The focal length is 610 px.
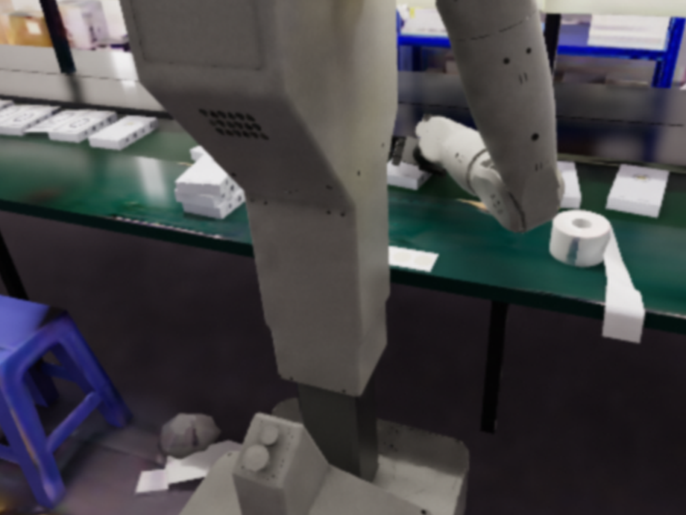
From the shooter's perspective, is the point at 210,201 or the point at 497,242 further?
the point at 210,201

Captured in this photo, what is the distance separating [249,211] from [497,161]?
0.382 m

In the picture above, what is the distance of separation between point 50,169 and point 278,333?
1.018m

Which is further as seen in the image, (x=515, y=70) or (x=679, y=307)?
(x=679, y=307)

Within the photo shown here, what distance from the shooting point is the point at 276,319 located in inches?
41.87

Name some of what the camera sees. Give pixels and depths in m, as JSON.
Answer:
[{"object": "white box", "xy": [650, 183], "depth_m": 1.390}, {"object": "white roll", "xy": [568, 243], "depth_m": 1.161}, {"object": "blue plastic stool", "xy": [22, 331], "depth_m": 1.587}]

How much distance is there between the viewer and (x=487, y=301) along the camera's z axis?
7.480 feet

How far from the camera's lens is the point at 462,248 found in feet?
4.123

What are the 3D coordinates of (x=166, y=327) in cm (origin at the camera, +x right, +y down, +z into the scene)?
(-64.9, 25.7, 227.6)

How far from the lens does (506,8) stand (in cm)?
69.8

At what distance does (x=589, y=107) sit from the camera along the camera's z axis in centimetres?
189.4

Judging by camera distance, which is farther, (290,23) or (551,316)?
(551,316)

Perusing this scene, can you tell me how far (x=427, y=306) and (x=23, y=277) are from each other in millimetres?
1695

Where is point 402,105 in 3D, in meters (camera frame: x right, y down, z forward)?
(0.199, -0.502, 2.008)

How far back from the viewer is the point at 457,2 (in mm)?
707

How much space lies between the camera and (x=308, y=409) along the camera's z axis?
1.190 meters

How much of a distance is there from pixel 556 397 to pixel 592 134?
79.7cm

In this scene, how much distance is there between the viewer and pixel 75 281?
101.15 inches
